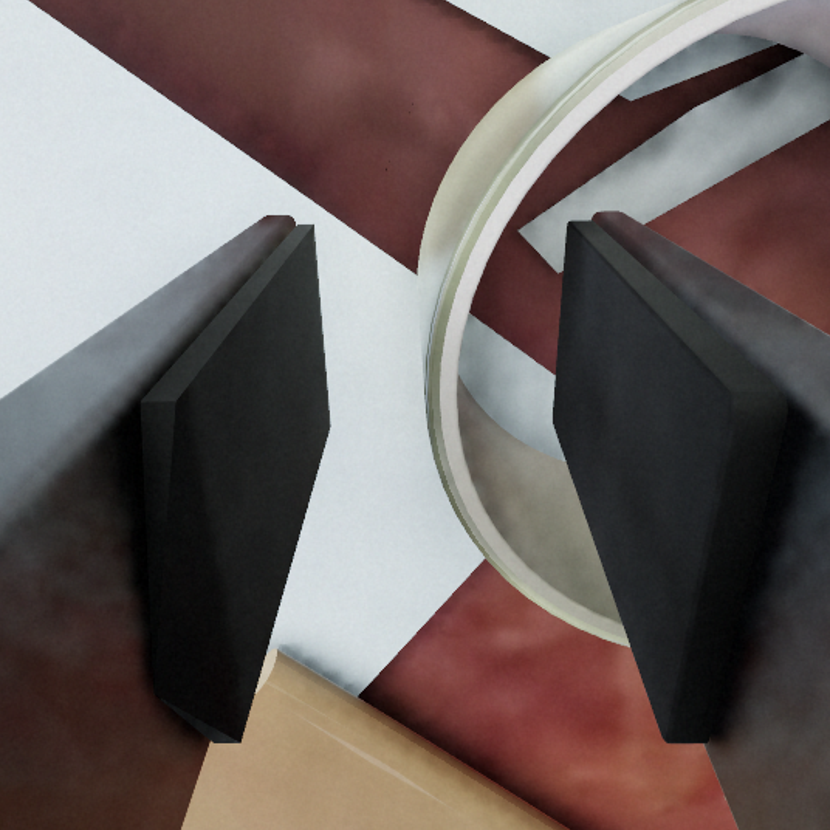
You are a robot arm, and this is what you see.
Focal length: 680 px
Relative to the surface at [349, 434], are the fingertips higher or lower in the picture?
Higher

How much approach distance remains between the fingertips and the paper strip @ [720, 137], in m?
0.033 m

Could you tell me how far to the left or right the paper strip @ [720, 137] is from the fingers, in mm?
Right by 45 mm

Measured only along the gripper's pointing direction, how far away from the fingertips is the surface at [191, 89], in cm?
3.7 cm

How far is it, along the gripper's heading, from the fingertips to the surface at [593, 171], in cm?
3.6 cm

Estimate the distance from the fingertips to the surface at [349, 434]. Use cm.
5.1 cm

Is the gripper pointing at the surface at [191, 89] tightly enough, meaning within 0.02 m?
No

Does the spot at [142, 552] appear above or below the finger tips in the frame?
Below

